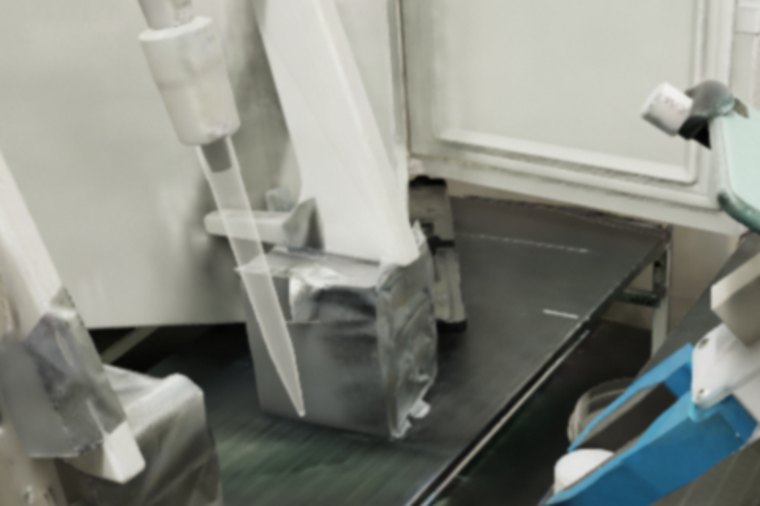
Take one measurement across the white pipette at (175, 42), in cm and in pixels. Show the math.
Real size ≈ 3.7 cm
Endpoints: (142, 52), (216, 30)
Size in pixels = √((216 − 142)² + (52 − 30)²) = 77 px
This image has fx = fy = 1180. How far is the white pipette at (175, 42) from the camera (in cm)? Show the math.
Distance = focal length × real size / size in pixels = 1180 × 3.7 / 77 = 56.7 cm
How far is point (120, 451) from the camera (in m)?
0.54
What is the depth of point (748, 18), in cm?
88.2
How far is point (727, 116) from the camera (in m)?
0.53
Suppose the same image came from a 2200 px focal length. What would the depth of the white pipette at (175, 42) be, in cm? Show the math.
Distance = focal length × real size / size in pixels = 2200 × 3.7 / 77 = 105.7 cm
